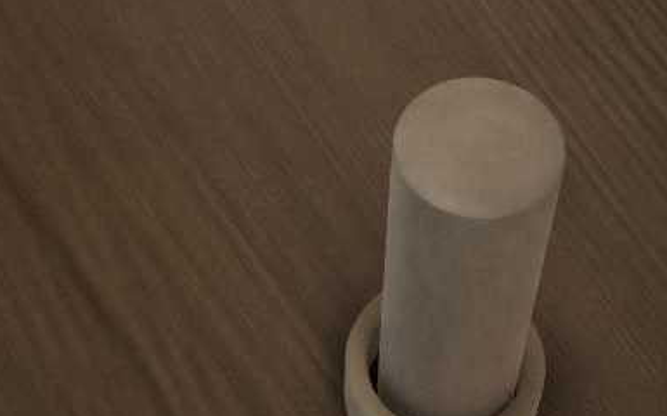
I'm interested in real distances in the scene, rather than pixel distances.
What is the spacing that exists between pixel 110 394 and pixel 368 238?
2.67 inches

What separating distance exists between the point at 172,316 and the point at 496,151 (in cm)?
11.4

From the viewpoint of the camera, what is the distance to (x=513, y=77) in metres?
0.389

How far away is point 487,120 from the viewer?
267 millimetres

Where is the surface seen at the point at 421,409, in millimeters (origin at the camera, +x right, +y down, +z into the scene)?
(18, 41, 320)

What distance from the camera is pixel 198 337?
0.350 m

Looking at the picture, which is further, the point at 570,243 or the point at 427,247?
the point at 570,243

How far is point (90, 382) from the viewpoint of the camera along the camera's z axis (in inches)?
13.54

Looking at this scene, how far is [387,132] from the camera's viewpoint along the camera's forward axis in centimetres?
38.0

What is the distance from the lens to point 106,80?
1.272ft

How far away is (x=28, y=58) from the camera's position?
0.391 m

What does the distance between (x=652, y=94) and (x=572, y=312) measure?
66mm

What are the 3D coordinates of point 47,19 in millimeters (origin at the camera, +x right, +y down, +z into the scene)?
(-71, -47, 398)

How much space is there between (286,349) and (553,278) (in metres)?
0.063

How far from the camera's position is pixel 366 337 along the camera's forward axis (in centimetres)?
33.1

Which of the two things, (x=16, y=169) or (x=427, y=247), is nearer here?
(x=427, y=247)

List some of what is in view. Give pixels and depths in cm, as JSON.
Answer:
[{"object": "thick wooden cylinder", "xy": [465, 356], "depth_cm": 29.8}]
